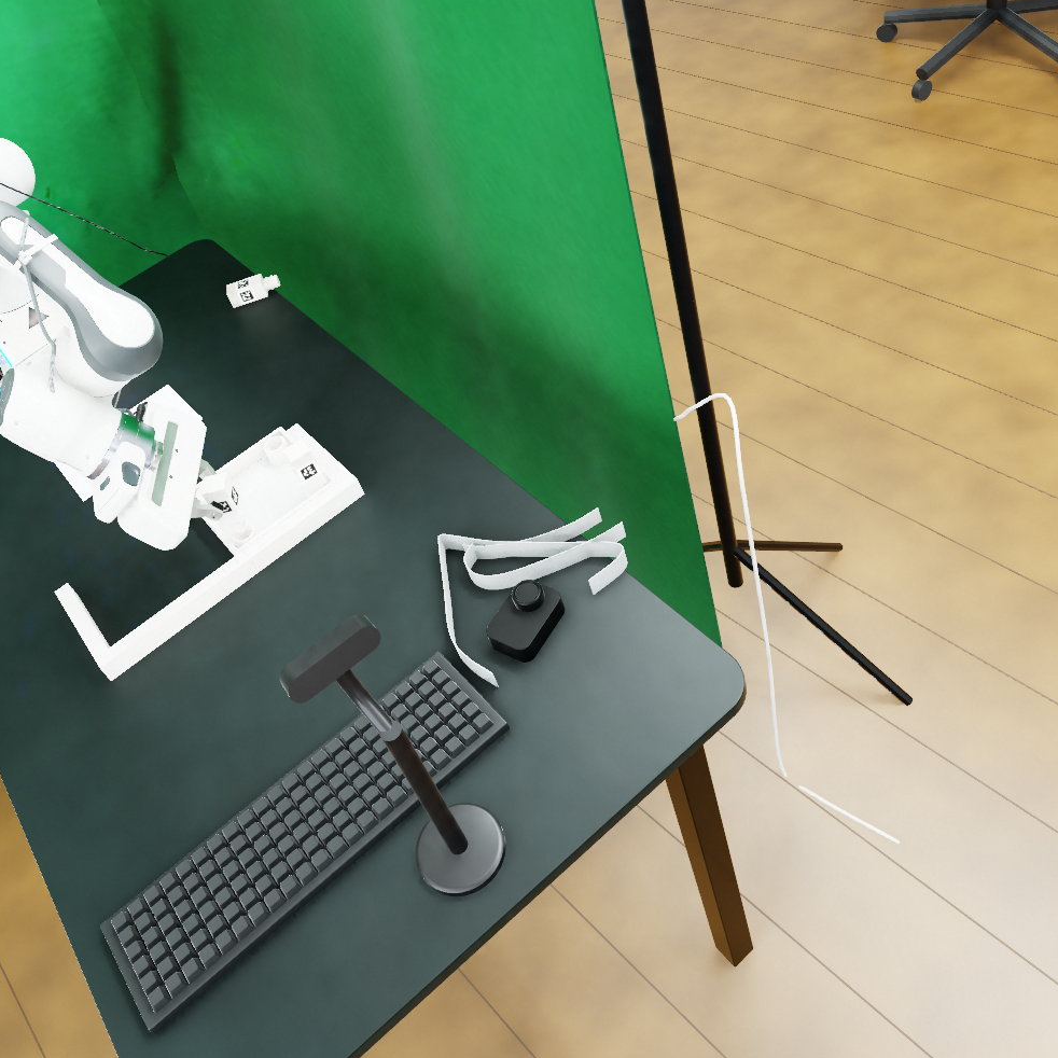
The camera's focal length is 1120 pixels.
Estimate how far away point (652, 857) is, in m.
1.781
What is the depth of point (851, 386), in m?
2.397
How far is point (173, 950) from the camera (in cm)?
108.2
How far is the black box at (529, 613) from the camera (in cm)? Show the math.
Actual size ≈ 9.0 cm
Edges: (503, 653), (547, 587)
Size in pixels = √((547 - 503)² + (653 - 587)²) = 79 px
Distance from the camera = focal length · actual size / size in pixels = 1120 · 9.0 / 79 = 127.6 cm
